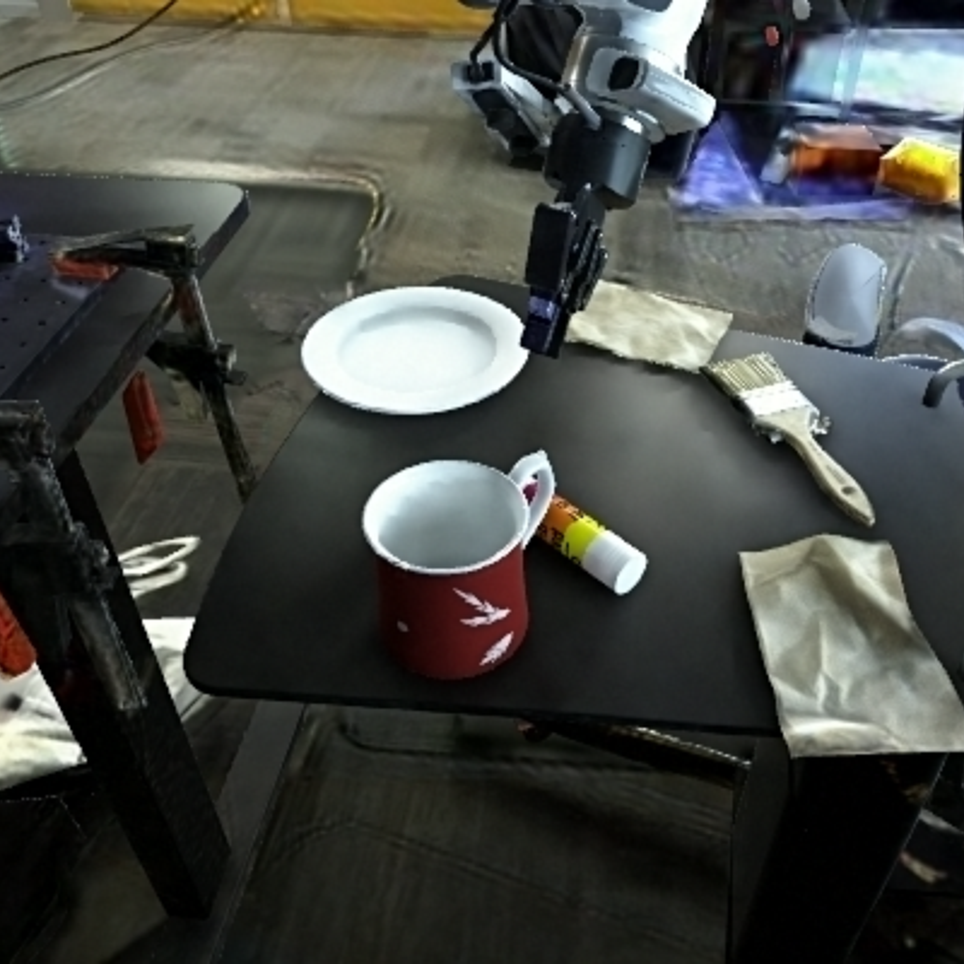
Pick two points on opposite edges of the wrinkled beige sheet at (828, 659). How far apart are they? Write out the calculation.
True span ≈ 10.1 cm
Opposite edges: (769, 674), (922, 636)
Span in the image = √((922 − 769)² + (674 − 636)²) = 158 px
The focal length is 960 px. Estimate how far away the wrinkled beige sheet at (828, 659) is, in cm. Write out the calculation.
Distance = focal length × true span / span in the image = 960 × 10.1 / 158 = 61.4 cm
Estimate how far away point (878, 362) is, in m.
0.844
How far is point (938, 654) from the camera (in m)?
0.597
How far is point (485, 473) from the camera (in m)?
0.574
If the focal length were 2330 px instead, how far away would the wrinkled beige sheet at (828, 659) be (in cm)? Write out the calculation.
Distance = focal length × true span / span in the image = 2330 × 10.1 / 158 = 148.9 cm
